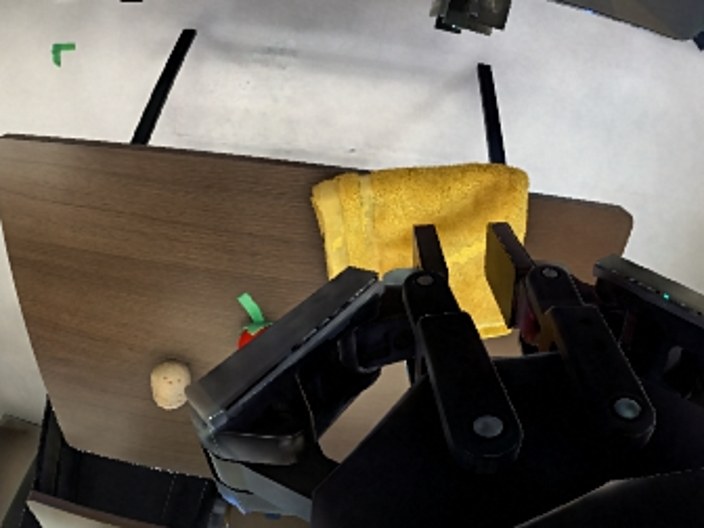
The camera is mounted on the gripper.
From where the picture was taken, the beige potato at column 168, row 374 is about 0.461 meters away.
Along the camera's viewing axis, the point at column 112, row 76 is 0.989 meters out.
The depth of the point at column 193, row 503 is 1.292 meters.
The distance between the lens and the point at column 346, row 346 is 0.123 meters.
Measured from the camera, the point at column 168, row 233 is 0.408 meters away.
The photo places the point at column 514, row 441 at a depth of 0.070 meters.
